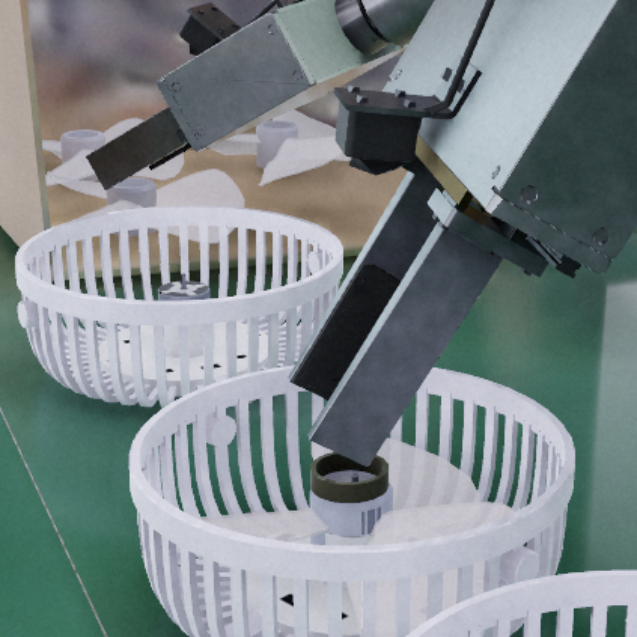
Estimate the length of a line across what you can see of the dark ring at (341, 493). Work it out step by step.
Real size ≈ 2.8 cm
Edges: (310, 477), (388, 477)
Size in the image = 388 - 310 = 78 px
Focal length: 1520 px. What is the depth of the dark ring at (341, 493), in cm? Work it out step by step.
Distance = focal length × real size / size in the image = 1520 × 2.8 / 78 = 54.6 cm
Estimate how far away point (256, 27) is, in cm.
78.9
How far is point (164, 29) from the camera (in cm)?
116.1
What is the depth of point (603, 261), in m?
0.454
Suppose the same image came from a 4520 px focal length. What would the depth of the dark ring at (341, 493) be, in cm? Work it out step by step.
Distance = focal length × real size / size in the image = 4520 × 2.8 / 78 = 162.3 cm
